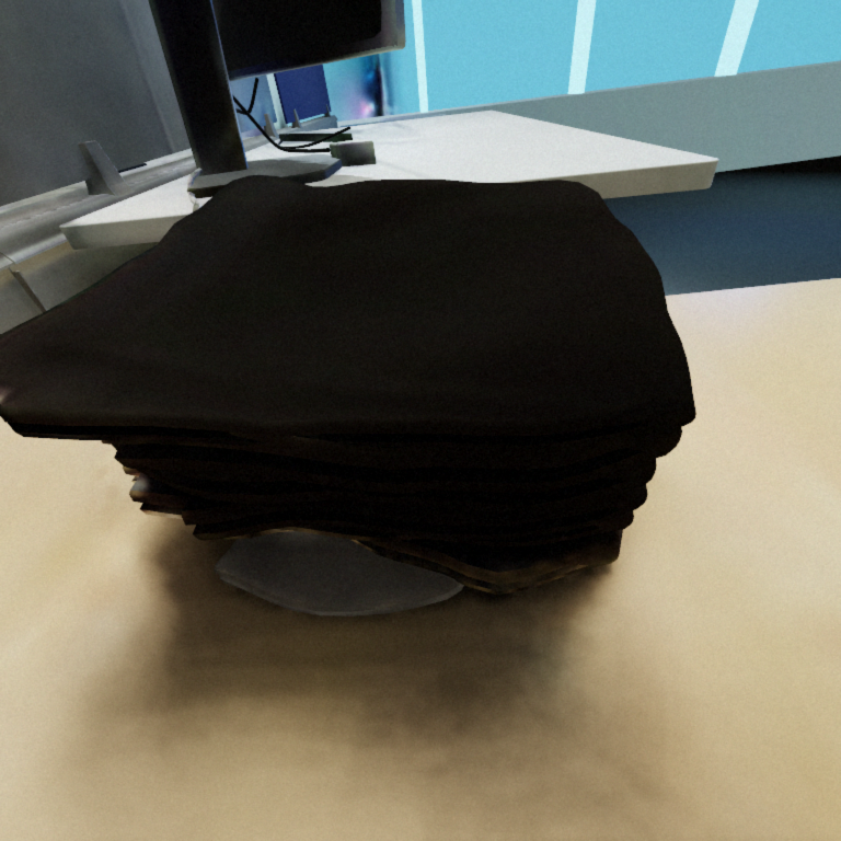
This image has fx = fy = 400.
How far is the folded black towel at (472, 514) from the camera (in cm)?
12.0
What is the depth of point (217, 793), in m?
0.113
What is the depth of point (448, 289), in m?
0.116
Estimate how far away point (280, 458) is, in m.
0.092
